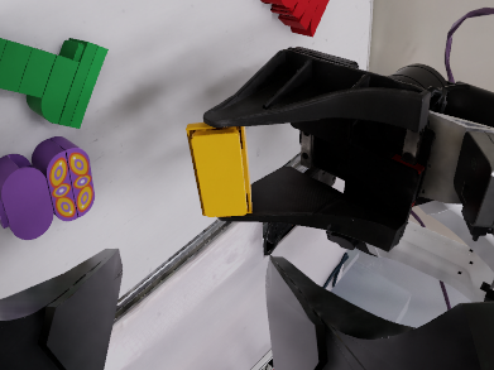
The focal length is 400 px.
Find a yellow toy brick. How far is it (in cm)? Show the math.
Location: (230, 173)
Edges: (194, 171), (248, 166)
Apparent span = sqrt((248 - 194)^2 + (171 - 166)^2) = 54 px
Physical span ≈ 3.2 cm
Depth = focal length * physical span / apparent span = 400 * 3.2 / 54 = 23.7 cm
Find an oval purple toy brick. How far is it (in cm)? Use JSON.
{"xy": [17, 205], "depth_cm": 27.3}
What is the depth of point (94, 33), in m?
0.284
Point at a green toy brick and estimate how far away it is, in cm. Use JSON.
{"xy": [14, 62], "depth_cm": 22.1}
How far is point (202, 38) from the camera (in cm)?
36.5
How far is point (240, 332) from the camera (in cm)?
76.2
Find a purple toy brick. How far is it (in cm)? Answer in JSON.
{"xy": [73, 152], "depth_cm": 29.0}
